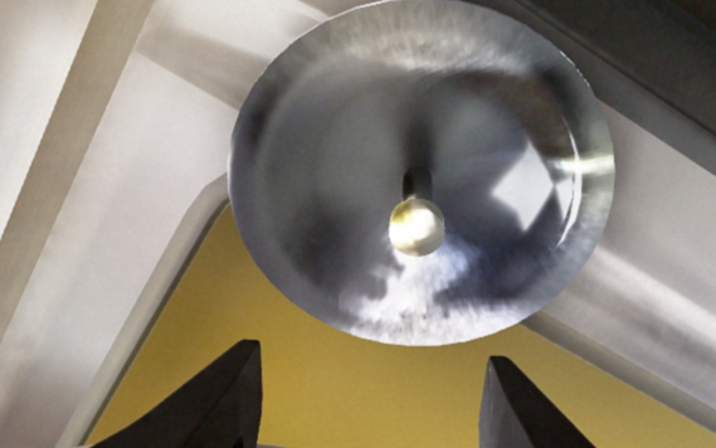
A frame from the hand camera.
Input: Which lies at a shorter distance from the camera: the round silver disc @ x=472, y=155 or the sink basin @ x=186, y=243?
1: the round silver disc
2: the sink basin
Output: 1
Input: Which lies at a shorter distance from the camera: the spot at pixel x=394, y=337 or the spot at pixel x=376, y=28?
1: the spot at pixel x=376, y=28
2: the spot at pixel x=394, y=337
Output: 1
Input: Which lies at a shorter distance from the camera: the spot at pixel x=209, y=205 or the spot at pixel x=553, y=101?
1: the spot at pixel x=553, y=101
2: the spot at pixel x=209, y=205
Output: 1
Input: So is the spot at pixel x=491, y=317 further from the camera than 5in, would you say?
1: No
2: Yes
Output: 2
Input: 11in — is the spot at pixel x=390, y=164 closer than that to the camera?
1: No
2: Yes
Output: 2
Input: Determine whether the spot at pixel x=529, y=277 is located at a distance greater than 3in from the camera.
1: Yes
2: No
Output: 1
